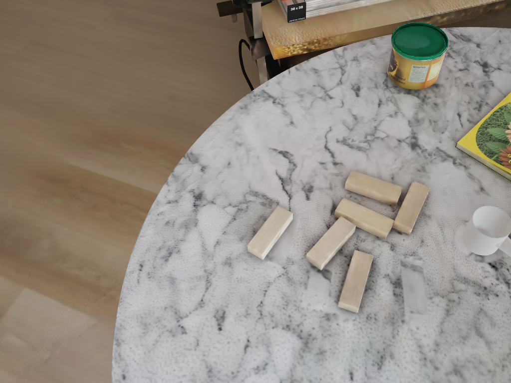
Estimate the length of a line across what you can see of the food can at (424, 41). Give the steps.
Real span ≈ 8.7 cm
Edge pixels: (391, 41), (447, 41)
Apparent span = 447 - 391 = 56 px
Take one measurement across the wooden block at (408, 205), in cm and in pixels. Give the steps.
Real span ≈ 2.5 cm
Edge pixels: (402, 203), (420, 211)
Apparent span = √((420 - 402)² + (211 - 203)²) = 20 px
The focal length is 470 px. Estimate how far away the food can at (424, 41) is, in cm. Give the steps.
Distance = focal length × real span / apparent span = 470 × 8.7 / 56 = 73.0 cm
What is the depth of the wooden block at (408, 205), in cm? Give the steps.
Distance = focal length × real span / apparent span = 470 × 2.5 / 20 = 58.8 cm
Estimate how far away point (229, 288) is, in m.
0.604
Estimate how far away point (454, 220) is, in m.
0.635
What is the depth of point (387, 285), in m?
0.590
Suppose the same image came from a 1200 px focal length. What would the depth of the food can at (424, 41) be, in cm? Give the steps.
Distance = focal length × real span / apparent span = 1200 × 8.7 / 56 = 186.4 cm
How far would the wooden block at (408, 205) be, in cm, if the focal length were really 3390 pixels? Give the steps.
Distance = focal length × real span / apparent span = 3390 × 2.5 / 20 = 423.8 cm
